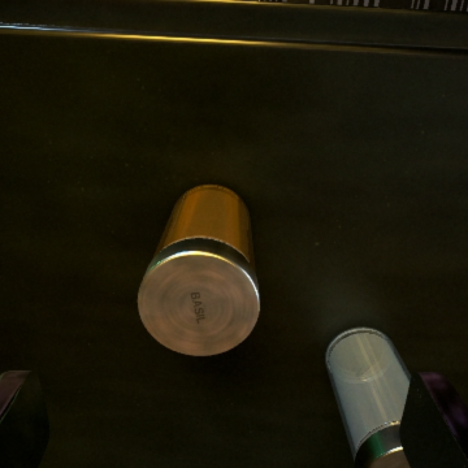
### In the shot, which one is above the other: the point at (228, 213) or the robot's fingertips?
The point at (228, 213) appears above the robot's fingertips in the shot.

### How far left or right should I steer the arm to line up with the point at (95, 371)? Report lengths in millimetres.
Seen from the wrist camera, the point at (95, 371) is offset from the fingertips by 87 mm left.

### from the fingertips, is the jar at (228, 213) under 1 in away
No.

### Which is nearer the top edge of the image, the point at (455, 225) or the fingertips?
The point at (455, 225) is nearer the top of the image than the fingertips.

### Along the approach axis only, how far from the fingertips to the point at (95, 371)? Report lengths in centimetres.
Along the gripper's pointing direction, the point at (95, 371) lies ahead of the fingertips by 13.5 cm.

